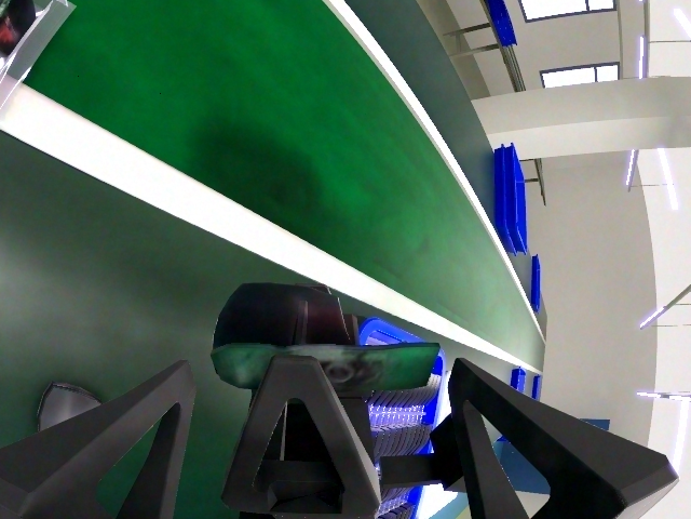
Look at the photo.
Prompt: depth from camera for the point at (x=308, y=124)
Response: ~43.9 cm

Prompt: Between the point at (x=317, y=424) and the point at (x=129, y=122), which is further from where the shot was taken?
Response: the point at (x=129, y=122)

Prompt: Farther one, the point at (x=439, y=173) or the point at (x=165, y=447)?
Response: the point at (x=439, y=173)

Prompt: Now find how far the point at (x=147, y=130) is from the point at (x=165, y=447).
Response: ~27.1 cm

Prompt: What's the camera's distance to the point at (x=12, y=183)?
Response: ~16.6 cm

Prompt: Range to the point at (x=147, y=130)?
Response: ~26.2 cm

Prompt: What is the true 3D distance from the point at (x=129, y=122) to the point at (x=439, y=173)?
Response: ~72.7 cm

Prompt: Distance of the point at (x=308, y=124) relative to the point at (x=317, y=424)?
Response: ~40.3 cm

